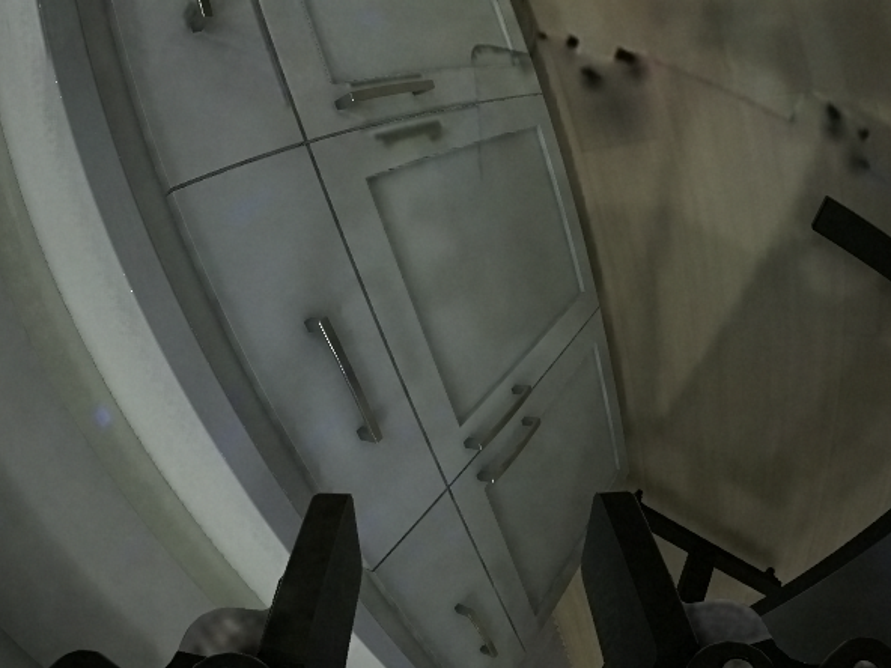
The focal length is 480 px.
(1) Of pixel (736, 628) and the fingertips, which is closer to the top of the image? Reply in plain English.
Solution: The fingertips are closer to the top edge than pixel (736, 628).
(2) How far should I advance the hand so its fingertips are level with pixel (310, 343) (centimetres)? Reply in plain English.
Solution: 38.5 centimetres ahead.
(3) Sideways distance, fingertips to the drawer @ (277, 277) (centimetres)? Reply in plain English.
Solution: Just about 18.3 centimetres to the left.
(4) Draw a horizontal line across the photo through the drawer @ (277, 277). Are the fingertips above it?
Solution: No.
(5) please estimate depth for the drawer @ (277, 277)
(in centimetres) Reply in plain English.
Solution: 44.7 centimetres or so.
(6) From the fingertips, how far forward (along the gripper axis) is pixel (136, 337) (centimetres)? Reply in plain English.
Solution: That'd be 29.3 centimetres.
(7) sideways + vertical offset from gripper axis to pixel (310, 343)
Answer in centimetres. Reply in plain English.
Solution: Shift 15.7 centimetres to the left and 9.5 centimetres down.
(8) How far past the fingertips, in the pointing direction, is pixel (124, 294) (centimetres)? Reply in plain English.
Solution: Close to 26.5 centimetres.
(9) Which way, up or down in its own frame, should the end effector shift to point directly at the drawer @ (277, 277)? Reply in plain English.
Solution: You'd move down.
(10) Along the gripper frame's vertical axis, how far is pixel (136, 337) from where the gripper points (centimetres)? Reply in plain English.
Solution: The gripper should go 5.5 centimetres down.
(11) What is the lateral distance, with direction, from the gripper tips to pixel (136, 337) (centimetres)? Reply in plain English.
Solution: 30.8 centimetres to the left, roughly.
